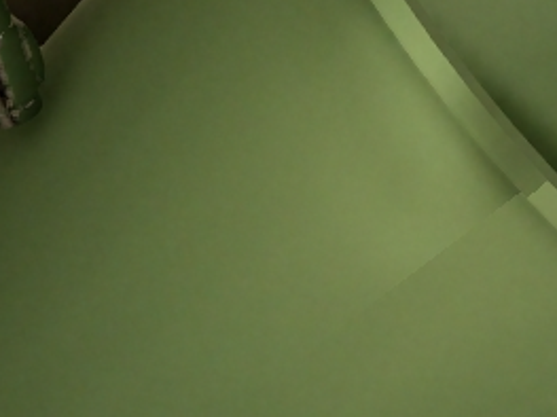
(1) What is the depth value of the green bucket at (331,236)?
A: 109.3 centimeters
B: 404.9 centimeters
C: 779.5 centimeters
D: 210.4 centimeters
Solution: A: 109.3 centimeters
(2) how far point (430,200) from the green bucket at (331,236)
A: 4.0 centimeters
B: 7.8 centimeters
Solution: A: 4.0 centimeters
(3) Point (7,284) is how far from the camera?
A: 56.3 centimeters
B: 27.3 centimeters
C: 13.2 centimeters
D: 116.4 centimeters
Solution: D: 116.4 centimeters
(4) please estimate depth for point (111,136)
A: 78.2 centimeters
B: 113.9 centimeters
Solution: B: 113.9 centimeters
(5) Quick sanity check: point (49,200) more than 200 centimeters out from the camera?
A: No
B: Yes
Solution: A: No
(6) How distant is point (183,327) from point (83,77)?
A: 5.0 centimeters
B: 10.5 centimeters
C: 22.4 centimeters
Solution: B: 10.5 centimeters
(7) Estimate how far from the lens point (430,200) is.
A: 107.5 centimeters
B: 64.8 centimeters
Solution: A: 107.5 centimeters
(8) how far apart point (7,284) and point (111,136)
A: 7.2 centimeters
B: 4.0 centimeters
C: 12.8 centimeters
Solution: A: 7.2 centimeters
